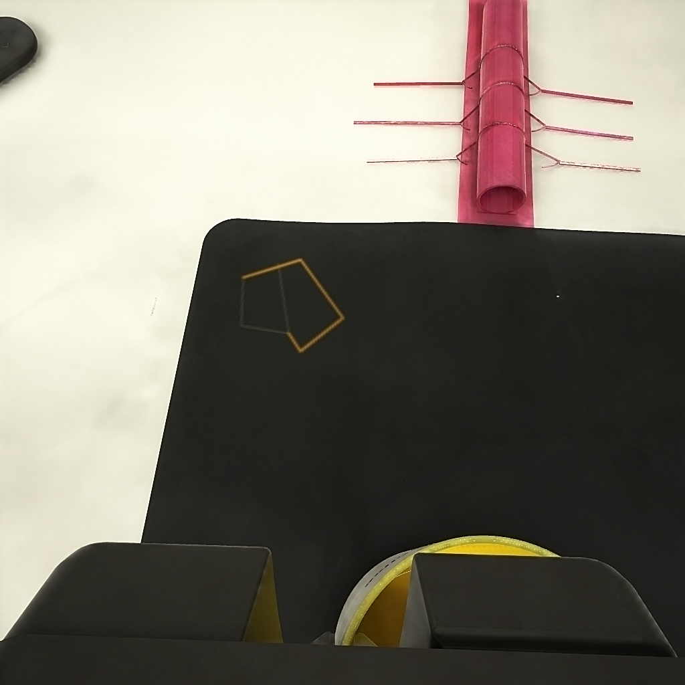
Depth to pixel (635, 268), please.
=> Roughly 28.6 cm.
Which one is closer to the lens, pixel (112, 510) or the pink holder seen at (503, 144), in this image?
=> Pixel (112, 510).
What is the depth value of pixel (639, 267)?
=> Roughly 28.6 cm.
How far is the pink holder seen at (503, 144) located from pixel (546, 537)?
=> Roughly 20.2 cm.
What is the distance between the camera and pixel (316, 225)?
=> Roughly 30.3 cm.
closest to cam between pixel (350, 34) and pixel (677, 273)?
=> Pixel (677, 273).
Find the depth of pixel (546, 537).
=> Roughly 23.7 cm.
